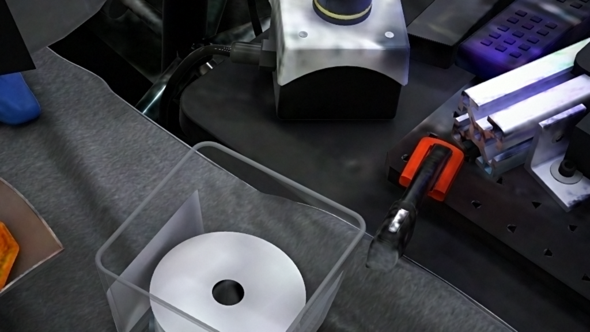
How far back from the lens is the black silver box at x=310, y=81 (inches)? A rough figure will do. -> 32 inches.
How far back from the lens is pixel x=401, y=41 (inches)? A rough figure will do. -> 31 inches.
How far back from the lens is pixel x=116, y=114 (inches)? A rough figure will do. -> 32 inches.
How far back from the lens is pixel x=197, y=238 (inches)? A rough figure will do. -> 28 inches.
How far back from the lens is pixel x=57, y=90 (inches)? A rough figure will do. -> 32 inches.
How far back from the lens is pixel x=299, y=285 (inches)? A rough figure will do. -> 27 inches.
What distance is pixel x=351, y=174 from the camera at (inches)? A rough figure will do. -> 32 inches.
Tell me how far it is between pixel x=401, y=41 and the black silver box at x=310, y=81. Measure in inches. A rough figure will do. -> 2 inches.
